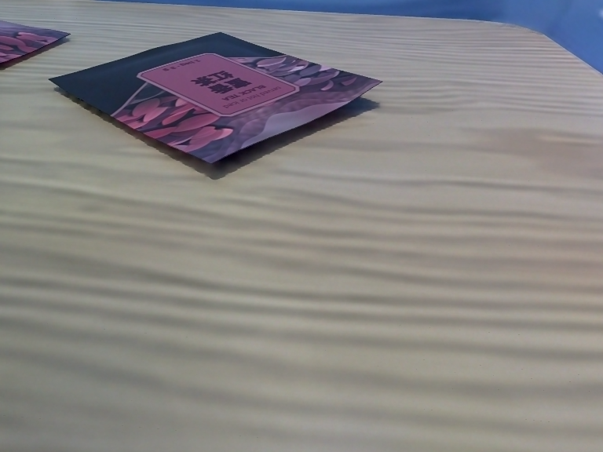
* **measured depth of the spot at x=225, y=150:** 126mm
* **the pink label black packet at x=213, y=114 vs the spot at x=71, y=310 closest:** The spot at x=71, y=310
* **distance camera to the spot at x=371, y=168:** 131mm
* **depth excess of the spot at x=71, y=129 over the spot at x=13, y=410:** 74mm
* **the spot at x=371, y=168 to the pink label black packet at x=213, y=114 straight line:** 52mm
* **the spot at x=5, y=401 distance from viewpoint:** 70mm
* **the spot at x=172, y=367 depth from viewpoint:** 76mm
